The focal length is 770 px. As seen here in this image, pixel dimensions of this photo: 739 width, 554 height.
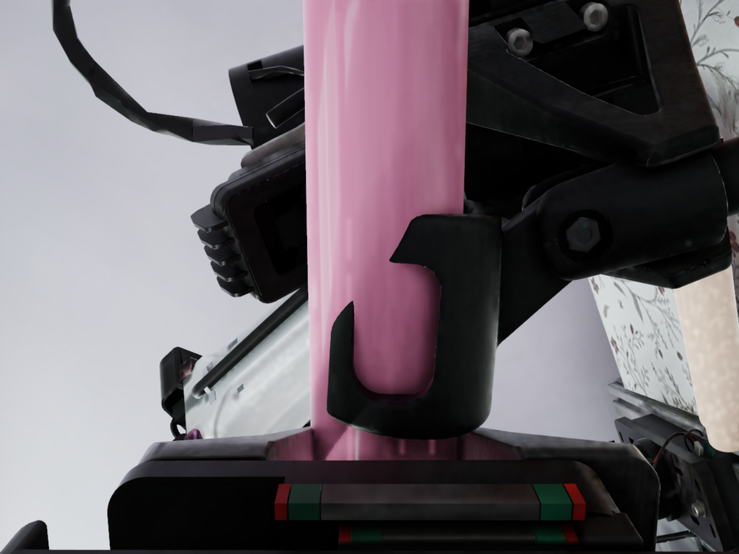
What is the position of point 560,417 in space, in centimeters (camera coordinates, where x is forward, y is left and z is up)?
(87.1, -21.8, -16.0)

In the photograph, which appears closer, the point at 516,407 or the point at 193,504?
the point at 193,504

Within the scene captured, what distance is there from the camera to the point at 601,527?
0.10 meters

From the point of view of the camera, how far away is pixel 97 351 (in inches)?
34.99

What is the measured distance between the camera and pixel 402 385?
15.6 centimetres

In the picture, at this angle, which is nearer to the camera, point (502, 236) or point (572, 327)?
point (502, 236)

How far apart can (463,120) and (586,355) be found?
2.509ft

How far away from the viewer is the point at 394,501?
9.6 cm

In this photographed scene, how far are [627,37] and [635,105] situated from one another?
30 millimetres

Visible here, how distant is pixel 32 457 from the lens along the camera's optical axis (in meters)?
0.89

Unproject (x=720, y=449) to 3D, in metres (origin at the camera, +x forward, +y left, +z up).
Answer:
(0.509, -0.234, -0.115)

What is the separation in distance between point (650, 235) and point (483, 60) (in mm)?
66

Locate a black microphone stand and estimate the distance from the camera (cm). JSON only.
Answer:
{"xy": [495, 288], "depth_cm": 15.7}

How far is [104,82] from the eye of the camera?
9.17 inches

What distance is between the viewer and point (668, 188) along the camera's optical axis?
0.501 ft

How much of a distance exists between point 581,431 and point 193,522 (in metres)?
0.82

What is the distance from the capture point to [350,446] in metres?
0.16

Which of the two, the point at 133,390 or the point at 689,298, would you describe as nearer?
the point at 689,298
